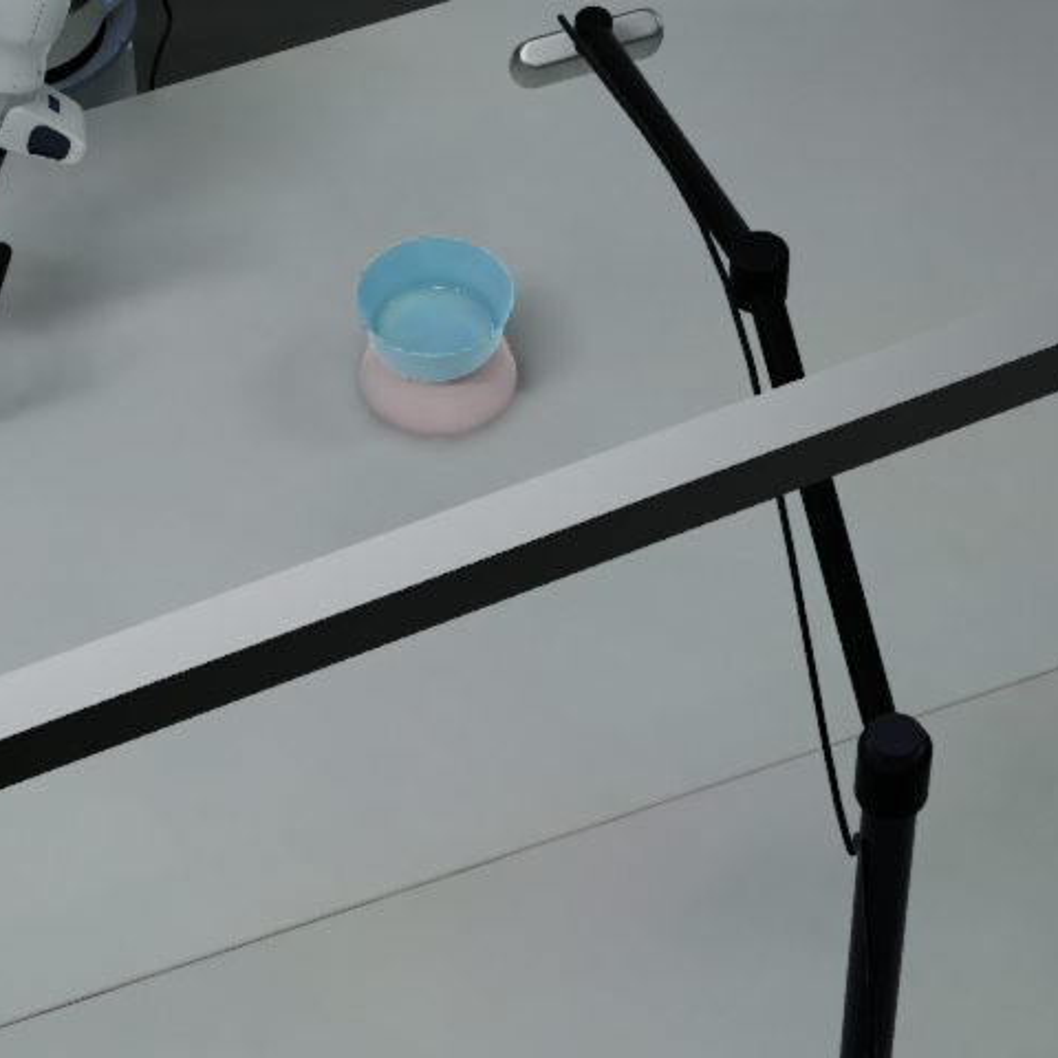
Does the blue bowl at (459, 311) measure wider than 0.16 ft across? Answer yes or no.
yes
